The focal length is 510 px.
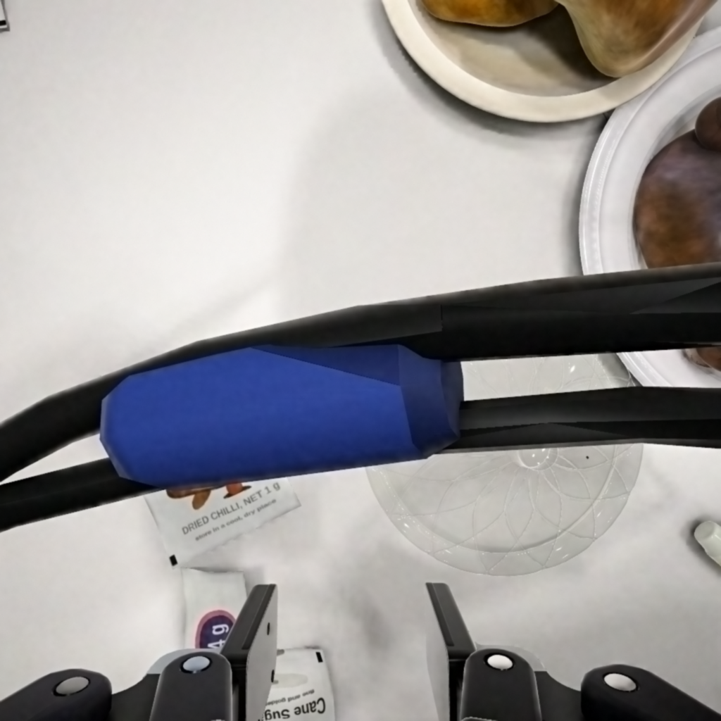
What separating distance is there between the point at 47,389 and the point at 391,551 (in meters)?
0.173

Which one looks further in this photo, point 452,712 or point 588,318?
point 452,712

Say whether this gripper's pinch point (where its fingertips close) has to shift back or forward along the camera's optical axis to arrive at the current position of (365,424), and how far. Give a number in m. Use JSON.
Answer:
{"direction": "back", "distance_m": 0.097}

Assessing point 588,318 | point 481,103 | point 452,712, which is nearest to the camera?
point 588,318

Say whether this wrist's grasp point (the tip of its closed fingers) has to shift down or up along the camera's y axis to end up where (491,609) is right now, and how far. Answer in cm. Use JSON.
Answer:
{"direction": "down", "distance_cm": 4.4}

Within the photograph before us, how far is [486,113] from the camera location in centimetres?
23.5

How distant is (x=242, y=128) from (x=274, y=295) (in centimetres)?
7.8

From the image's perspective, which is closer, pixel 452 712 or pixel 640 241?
pixel 452 712

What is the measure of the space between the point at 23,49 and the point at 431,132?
0.190 meters

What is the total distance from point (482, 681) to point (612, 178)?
0.213 metres

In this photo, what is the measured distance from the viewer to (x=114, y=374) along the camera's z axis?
4.6cm

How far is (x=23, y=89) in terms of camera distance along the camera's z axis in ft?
0.771

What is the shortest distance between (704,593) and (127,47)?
36.1cm

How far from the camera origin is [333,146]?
235 mm

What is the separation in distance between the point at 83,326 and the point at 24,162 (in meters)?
0.079

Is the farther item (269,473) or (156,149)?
(156,149)

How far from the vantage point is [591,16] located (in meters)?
0.184

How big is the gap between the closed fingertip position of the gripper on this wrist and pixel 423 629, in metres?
0.116

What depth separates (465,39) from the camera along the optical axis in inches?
9.14

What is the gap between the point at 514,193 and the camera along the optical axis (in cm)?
23.5

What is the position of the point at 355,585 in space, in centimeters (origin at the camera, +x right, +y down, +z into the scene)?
(-0.2, 10.2, 23.3)

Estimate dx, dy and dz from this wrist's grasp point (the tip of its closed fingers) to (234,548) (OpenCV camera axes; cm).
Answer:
(-5.5, 1.7, 9.9)

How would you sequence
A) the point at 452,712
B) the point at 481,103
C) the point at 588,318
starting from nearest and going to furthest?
the point at 588,318, the point at 452,712, the point at 481,103

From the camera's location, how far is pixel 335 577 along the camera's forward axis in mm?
233

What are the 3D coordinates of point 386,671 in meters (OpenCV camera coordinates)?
(0.012, 0.140, 0.233)

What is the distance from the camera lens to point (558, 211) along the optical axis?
235 mm

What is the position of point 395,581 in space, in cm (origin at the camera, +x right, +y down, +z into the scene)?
(1.6, 10.0, 23.3)
